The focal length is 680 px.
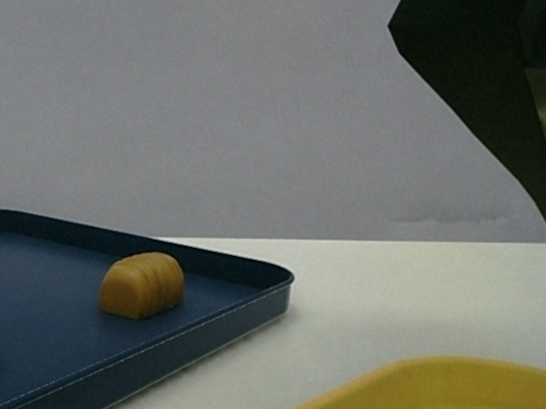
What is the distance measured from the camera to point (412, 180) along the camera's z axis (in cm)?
49.3

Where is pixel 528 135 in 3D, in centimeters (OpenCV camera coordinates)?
(4.8, -1.3, 13.3)

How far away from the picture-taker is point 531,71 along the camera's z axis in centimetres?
11.8

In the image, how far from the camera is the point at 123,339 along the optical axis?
0.215 m

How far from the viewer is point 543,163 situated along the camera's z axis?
13.8 cm

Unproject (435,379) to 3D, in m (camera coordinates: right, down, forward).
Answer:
(0.043, 0.047, 0.184)

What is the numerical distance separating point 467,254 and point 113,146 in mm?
227

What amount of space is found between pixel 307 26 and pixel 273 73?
39 millimetres

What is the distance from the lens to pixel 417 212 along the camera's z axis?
49.9 cm

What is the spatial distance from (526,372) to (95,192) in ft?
0.975

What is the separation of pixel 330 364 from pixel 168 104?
0.824 feet

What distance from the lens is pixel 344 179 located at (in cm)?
47.5

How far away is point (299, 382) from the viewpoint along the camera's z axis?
0.201m

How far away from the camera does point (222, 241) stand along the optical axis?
39.4 cm

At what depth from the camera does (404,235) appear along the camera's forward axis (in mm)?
499

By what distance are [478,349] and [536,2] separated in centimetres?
15.9

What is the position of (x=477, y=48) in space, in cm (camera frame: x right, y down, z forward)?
(3.4, -2.6, 11.8)
